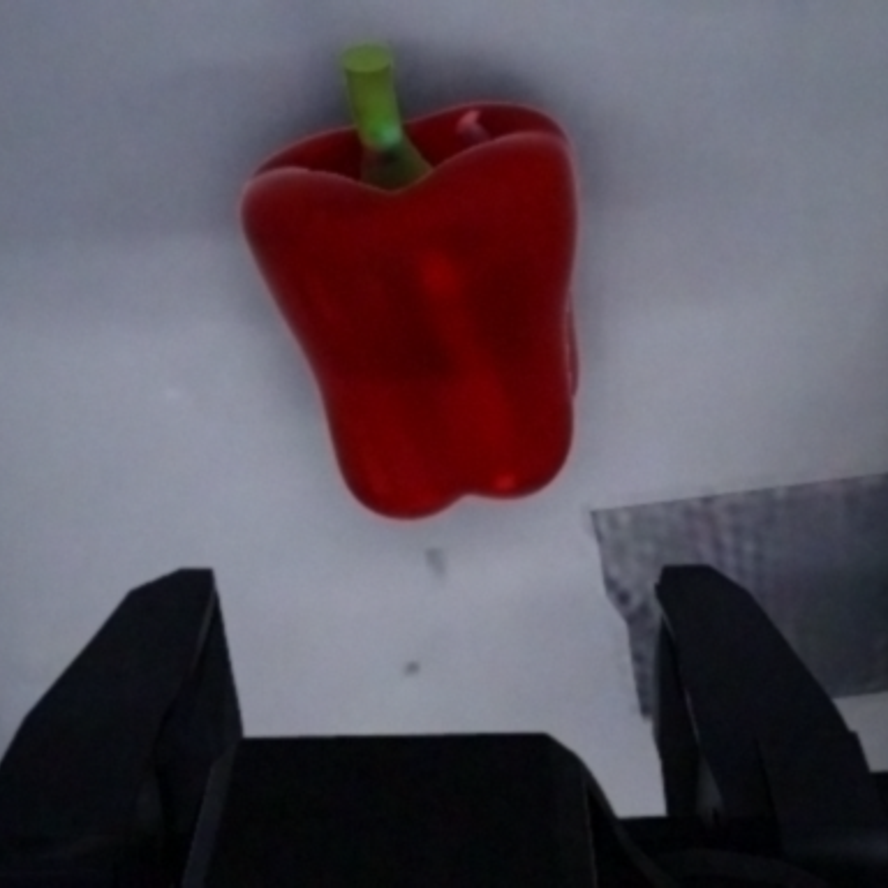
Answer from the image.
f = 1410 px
[INFO] the red bell pepper lateral offset relative to the gripper: right: 1 mm
[INFO] Euclidean distance to the surface at (778,114) from fingertips: 110 mm
[INFO] fingertip line-up move for the surface at (630,676): right: 32 mm, then down: 64 mm
[INFO] approach-axis distance from the fingertips to the red bell pepper: 41 mm
